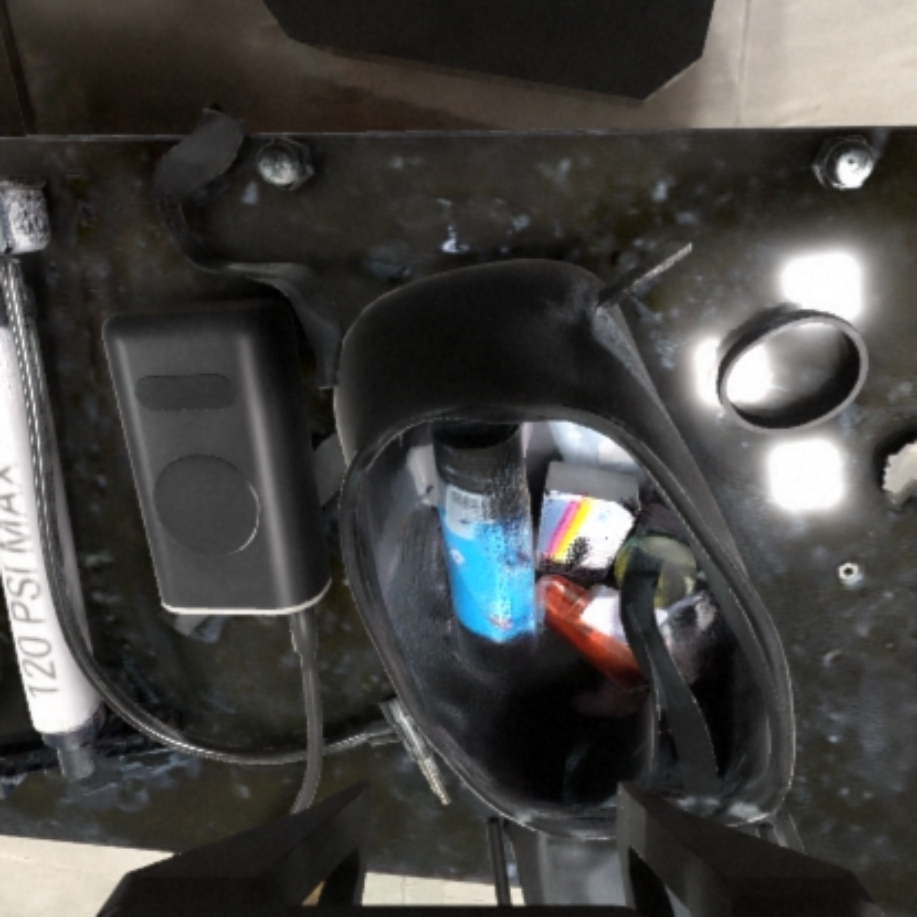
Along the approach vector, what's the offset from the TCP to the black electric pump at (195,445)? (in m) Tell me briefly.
About 0.168 m, forward only.

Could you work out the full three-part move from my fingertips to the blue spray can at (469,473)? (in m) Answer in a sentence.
It's 0.009 m to the left, 0.057 m up and 0.107 m forward.

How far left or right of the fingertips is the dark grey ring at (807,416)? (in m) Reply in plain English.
Roughly 0.130 m to the right for the dark grey ring at (807,416).

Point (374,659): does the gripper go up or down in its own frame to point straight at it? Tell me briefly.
Move down.

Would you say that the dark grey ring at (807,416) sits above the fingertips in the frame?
Yes.

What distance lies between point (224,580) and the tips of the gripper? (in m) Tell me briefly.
Something like 0.218 m.

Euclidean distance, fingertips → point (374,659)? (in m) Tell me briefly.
It's 0.248 m.

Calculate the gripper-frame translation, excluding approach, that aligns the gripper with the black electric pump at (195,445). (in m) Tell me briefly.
Correction is 0.127 m to the left and 0.058 m up.

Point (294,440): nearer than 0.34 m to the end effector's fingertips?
yes

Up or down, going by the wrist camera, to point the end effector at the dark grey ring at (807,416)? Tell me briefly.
Go up.

